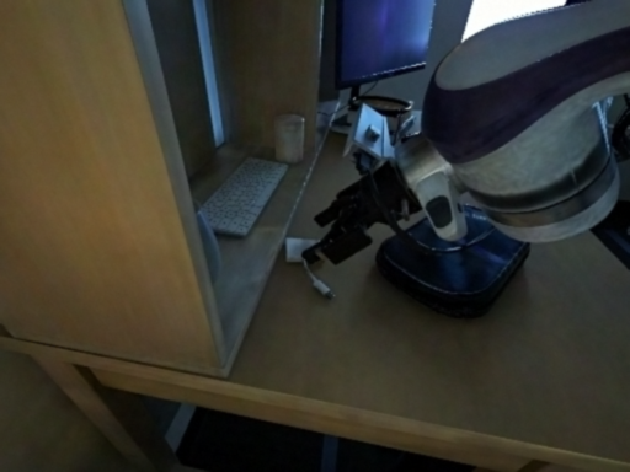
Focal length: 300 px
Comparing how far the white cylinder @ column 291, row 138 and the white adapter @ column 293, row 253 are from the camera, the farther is the white cylinder.
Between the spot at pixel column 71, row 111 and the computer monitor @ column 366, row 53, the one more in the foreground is the spot at pixel column 71, row 111.
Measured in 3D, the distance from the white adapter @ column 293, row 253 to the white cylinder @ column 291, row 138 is 31.9 cm.
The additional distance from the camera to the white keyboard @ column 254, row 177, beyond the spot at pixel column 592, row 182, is 40.3 cm.
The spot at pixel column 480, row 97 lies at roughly 17.6 cm from the camera.
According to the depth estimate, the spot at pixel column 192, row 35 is 56.0 cm from the camera.
